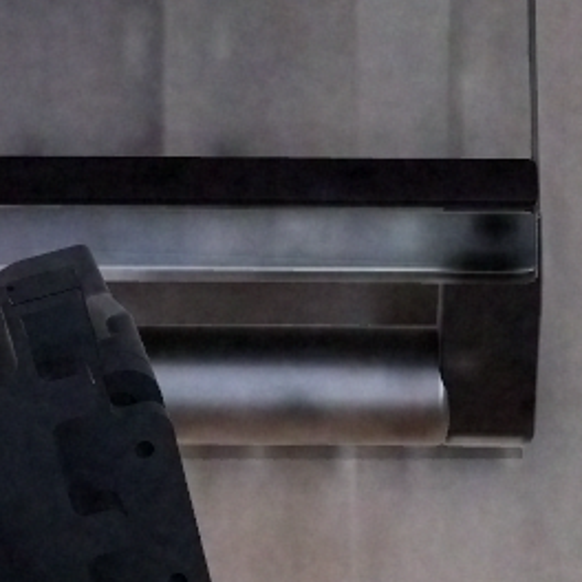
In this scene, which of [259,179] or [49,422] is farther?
[259,179]

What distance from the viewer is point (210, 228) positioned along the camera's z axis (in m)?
0.712

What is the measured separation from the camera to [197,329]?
28.79 inches

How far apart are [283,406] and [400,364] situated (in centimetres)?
2.0

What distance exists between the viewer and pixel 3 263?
709 millimetres

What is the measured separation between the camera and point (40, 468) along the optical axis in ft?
1.821

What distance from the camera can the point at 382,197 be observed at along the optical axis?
28.04 inches

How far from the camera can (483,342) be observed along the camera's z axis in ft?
2.363

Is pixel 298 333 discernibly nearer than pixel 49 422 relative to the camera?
No

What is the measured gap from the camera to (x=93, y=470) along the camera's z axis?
1.847 feet

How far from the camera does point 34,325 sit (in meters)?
0.553

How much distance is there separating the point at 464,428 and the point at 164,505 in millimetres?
169

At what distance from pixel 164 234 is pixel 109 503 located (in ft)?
0.508

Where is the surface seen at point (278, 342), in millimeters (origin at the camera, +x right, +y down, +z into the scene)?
(-2, 8, 728)

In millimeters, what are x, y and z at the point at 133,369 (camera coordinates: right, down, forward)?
(-20, 10, 571)

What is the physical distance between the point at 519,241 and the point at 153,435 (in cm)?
16.1

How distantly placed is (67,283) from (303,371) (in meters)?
0.172

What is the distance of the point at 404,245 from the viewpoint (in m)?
0.711

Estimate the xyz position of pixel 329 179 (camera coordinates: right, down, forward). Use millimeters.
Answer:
(6, -18, 713)

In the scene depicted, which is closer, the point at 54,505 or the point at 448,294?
the point at 54,505
